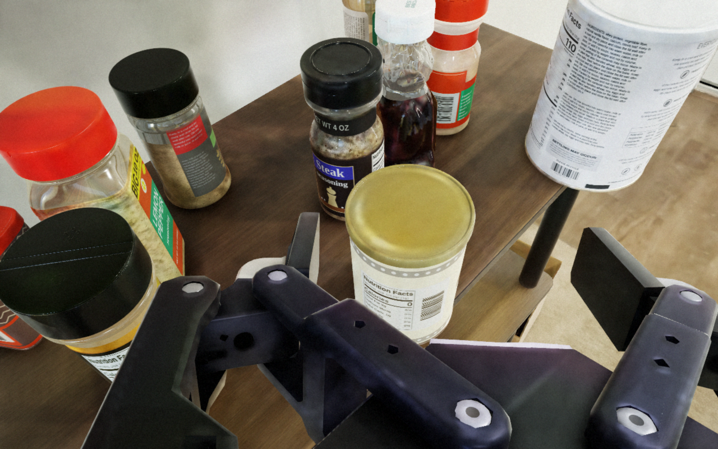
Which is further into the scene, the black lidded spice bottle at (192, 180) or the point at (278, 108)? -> The point at (278, 108)
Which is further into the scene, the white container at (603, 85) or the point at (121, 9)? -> The point at (121, 9)
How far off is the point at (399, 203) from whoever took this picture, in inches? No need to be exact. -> Around 10 in
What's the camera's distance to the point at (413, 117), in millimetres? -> Around 351 mm
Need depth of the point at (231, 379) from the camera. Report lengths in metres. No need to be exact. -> Around 0.31 m
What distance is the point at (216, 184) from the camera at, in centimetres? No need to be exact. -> Around 39 cm
